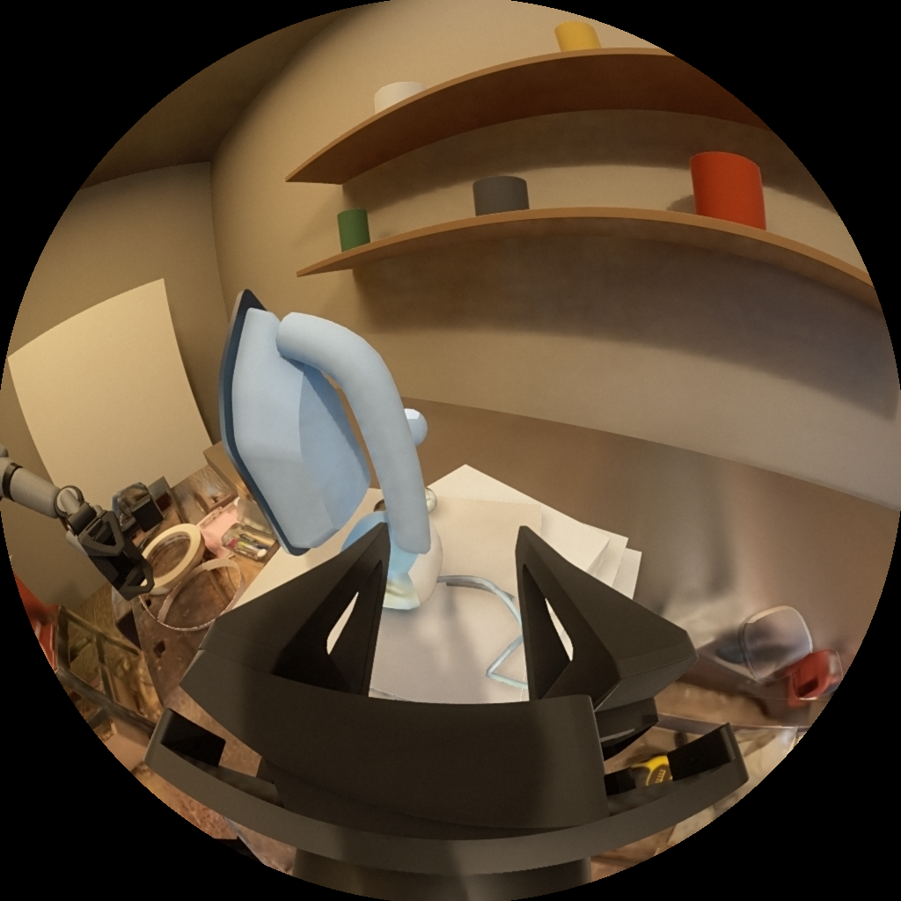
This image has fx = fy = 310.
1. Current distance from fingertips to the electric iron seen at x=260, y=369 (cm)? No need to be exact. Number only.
15
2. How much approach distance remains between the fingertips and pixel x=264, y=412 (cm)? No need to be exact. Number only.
7
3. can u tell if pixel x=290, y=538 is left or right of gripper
left
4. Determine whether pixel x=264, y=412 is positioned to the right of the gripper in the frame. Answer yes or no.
no
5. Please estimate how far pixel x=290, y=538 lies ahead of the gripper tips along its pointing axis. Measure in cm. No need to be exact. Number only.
7
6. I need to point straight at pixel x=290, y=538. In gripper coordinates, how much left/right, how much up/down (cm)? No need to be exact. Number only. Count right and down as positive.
(-13, 8)
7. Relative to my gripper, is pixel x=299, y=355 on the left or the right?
left
